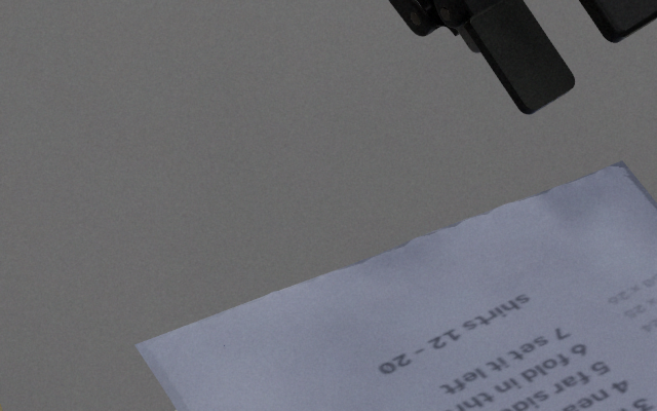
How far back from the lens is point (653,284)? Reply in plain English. Close to 639 mm.
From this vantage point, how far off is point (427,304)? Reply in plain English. It's about 654 mm away.
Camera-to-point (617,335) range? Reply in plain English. It's roughly 621 mm from the lens.
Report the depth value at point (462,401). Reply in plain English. I'd estimate 608 mm.
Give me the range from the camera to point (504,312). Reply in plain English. Maybe 642 mm.
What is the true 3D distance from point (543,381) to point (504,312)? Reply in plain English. ~40 mm
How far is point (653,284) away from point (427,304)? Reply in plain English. About 77 mm apart.
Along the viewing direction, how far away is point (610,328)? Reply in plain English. That's 625 mm.
